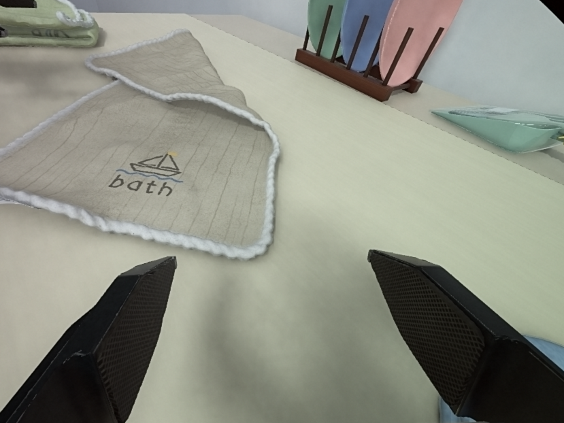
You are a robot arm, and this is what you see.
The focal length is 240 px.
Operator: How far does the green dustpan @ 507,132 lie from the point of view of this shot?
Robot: 13.6 inches
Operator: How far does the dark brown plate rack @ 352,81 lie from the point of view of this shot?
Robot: 16.9 inches
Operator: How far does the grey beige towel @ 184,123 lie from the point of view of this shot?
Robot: 9.7 inches
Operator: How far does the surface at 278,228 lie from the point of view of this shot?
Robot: 7.3 inches
